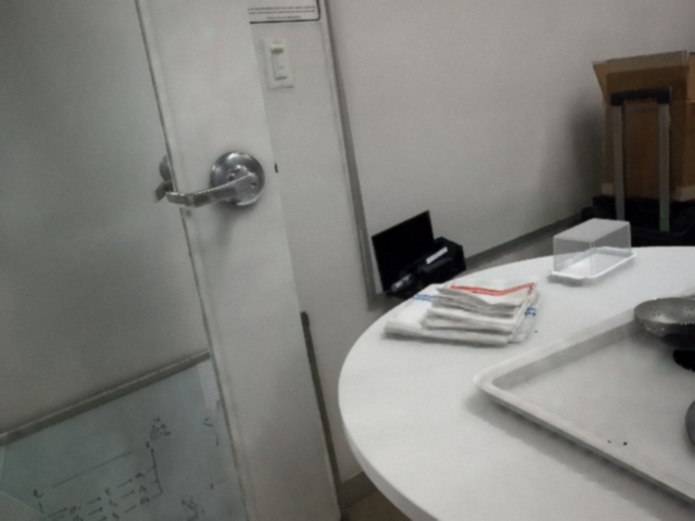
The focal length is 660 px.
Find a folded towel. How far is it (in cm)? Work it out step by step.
Location: (488, 295)
Opposite edges: (432, 303), (531, 303)
Size in the image = 531 - 432 = 99 px
Actual size ≈ 15.1 cm
Distance = focal length × actual size / size in the image = 660 × 15.1 / 99 = 100.7 cm
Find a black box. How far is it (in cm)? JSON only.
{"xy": [429, 275], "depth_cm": 164.9}
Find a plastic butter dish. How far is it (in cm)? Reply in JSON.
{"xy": [624, 263], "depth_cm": 118.0}
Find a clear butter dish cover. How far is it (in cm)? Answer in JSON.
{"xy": [613, 244], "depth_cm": 115.0}
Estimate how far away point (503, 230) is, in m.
1.958
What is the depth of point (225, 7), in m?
1.032
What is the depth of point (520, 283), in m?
1.039
